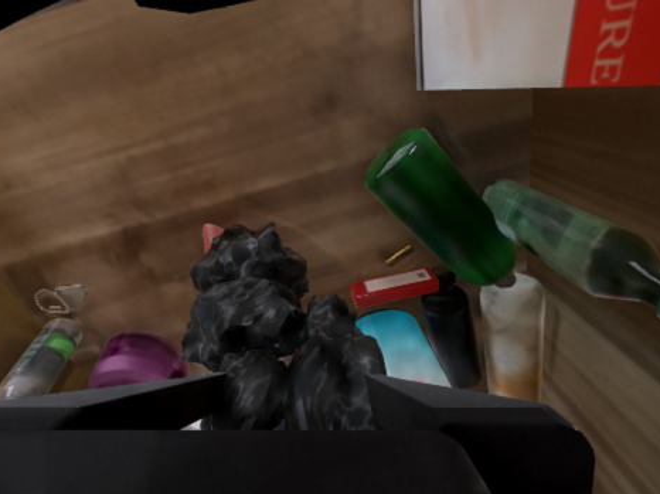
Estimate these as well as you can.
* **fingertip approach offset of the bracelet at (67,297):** 5 inches
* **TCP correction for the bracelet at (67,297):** Left 7 inches, then up 0 inches
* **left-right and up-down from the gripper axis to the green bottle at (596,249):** Right 5 inches, then up 2 inches
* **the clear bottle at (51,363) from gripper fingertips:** 8 inches
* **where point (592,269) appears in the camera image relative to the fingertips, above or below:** Above
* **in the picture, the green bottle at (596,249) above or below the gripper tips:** Above
